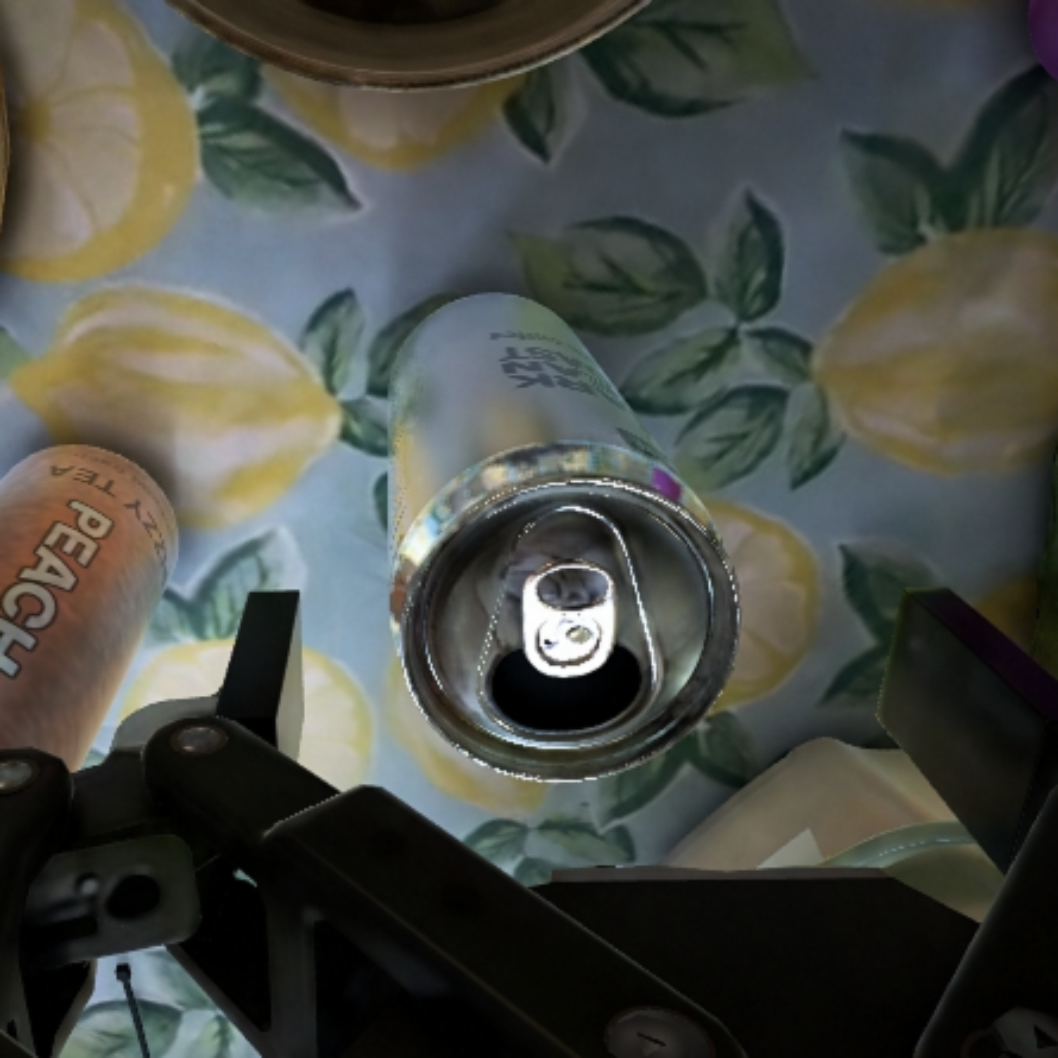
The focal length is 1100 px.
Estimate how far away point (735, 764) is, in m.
0.364
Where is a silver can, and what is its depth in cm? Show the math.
Location: (500, 502)
Edges: (396, 646), (660, 448)
Span in the image = sqrt((660 - 396)^2 + (646 - 448)^2) = 330 px
Actual span ≈ 5.4 cm
Depth = focal length * actual span / span in the image = 1100 * 5.4 / 330 = 18.0 cm
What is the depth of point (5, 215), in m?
0.296
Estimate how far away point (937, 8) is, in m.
0.273
